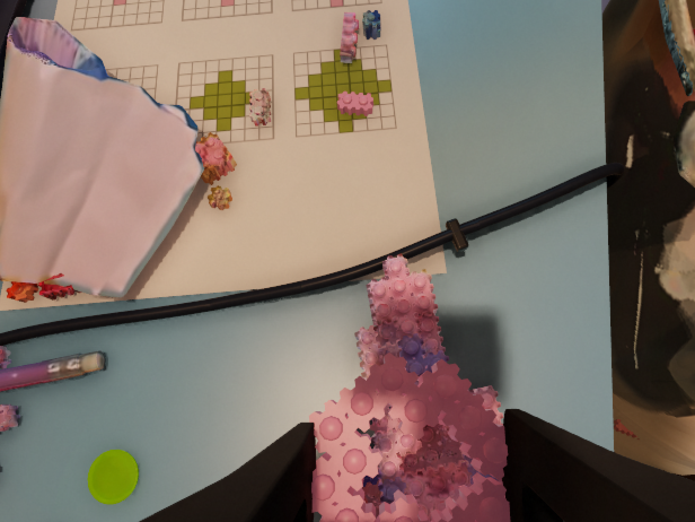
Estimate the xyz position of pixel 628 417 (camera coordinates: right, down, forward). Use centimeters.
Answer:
(18.3, 10.1, 34.6)

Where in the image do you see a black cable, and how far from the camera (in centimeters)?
[345,276], 21.9 centimeters

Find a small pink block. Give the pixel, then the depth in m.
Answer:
(344, 101), 0.244 m

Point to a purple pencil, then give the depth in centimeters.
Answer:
(75, 370), 22.0 centimeters

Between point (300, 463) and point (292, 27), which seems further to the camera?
point (292, 27)

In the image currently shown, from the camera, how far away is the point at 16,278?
22.9 cm

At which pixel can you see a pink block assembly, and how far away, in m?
[441,397], 0.104 m

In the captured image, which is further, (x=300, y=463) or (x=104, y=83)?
(x=104, y=83)

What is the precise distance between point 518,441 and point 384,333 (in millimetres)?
100

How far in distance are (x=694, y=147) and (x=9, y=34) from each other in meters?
0.286

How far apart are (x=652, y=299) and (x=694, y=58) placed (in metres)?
0.119

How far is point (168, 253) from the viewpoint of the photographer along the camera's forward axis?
0.237m

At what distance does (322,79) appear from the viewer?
0.256 metres

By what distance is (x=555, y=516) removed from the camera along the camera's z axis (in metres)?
0.089

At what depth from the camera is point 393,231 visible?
23.4 centimetres

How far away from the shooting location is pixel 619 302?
29.0 centimetres

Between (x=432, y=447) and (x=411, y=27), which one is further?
(x=411, y=27)

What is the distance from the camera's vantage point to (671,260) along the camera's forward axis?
24.4 cm

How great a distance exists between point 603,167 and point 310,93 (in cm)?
13.5

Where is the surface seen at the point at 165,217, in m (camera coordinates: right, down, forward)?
(-0.075, -0.018, 0.229)

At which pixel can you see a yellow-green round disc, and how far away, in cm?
(108, 469), 21.4 cm

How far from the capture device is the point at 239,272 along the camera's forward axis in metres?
0.233
